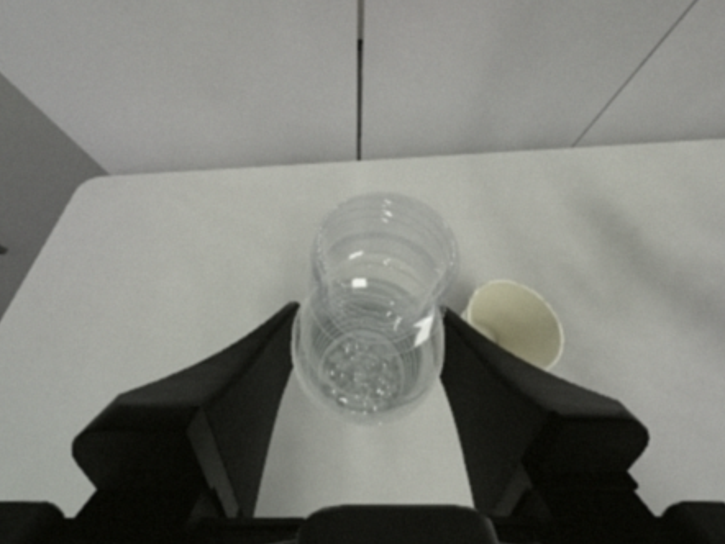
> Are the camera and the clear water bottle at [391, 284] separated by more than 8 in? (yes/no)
No.
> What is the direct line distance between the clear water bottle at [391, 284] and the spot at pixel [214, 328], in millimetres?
248 mm.
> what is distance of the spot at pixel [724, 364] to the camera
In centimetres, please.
27.1 cm.
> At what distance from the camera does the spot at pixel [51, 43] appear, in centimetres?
26.5 cm.
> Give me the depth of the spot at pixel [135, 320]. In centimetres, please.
28.1 cm.
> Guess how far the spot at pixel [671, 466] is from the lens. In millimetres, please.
227 mm.
